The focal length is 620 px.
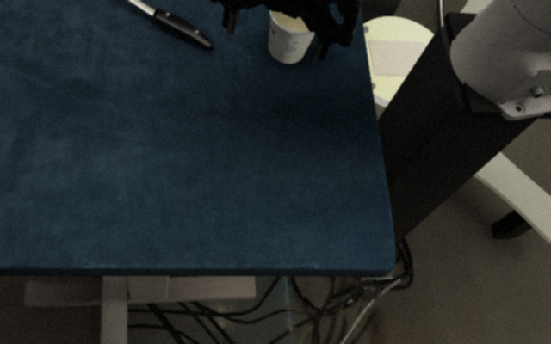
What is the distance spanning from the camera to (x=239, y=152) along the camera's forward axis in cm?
78.0

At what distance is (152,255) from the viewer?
70.6 cm

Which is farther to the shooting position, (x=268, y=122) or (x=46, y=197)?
(x=268, y=122)

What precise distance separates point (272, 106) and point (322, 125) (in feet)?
0.231

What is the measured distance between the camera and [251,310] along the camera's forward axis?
4.649ft

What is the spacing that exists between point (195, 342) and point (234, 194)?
71.5 centimetres

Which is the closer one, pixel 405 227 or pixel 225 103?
pixel 225 103

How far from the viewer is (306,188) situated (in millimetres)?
775

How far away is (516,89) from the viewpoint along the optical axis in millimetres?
829

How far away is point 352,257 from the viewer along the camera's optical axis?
74.8cm

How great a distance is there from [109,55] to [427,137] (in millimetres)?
491

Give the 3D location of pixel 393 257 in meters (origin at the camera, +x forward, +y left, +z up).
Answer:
(0.757, -0.143, -0.104)

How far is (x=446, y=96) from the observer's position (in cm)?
90.8

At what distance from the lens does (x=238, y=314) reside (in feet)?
4.623

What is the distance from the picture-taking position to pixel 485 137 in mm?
968

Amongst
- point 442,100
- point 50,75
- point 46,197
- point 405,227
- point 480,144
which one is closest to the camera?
point 46,197

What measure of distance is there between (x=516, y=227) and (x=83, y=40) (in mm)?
1133

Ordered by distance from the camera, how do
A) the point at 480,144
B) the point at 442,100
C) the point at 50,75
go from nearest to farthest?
the point at 50,75 → the point at 442,100 → the point at 480,144

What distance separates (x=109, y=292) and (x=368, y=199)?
0.775 m

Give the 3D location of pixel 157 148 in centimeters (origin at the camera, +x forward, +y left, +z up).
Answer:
(76.3, 14.4, 2.9)

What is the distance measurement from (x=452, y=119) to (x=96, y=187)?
507 millimetres

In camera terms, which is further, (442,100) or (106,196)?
(442,100)

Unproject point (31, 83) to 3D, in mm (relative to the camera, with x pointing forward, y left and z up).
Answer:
(769, 302, 109)
